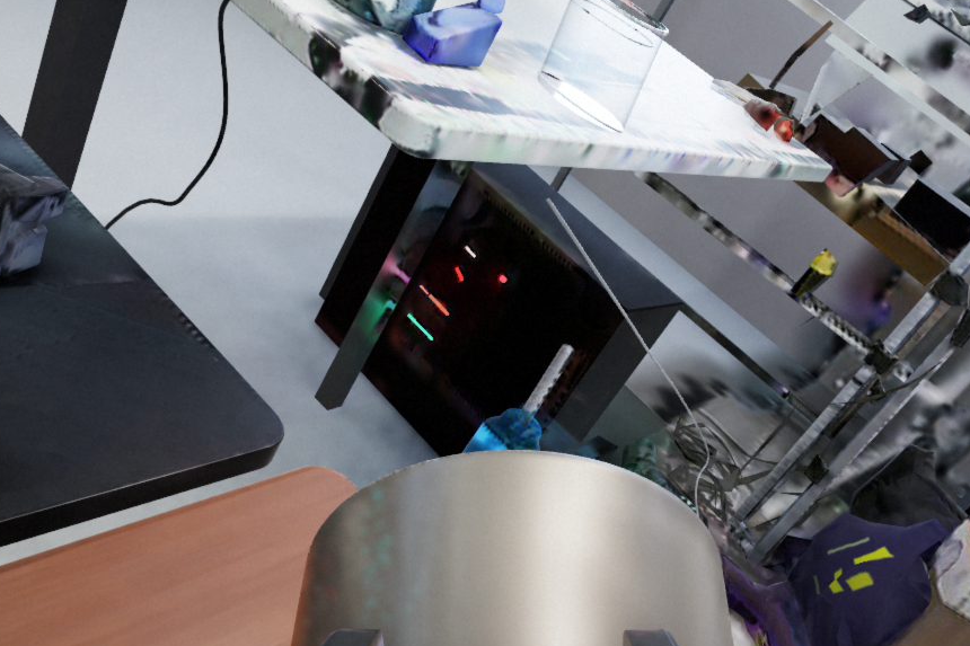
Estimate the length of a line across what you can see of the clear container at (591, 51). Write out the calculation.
Actual size: about 10.0 cm
Edge pixels: (555, 35), (646, 77)
Size in pixels = sqrt((646 - 555)^2 + (77 - 35)^2) = 100 px
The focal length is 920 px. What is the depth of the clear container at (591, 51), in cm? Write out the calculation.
Distance = focal length * actual size / size in pixels = 920 * 10.0 / 100 = 92.0 cm
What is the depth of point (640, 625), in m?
0.15
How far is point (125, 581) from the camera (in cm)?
30.9
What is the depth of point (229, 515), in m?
0.35
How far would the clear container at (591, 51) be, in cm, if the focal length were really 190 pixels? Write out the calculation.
Distance = focal length * actual size / size in pixels = 190 * 10.0 / 100 = 19.0 cm
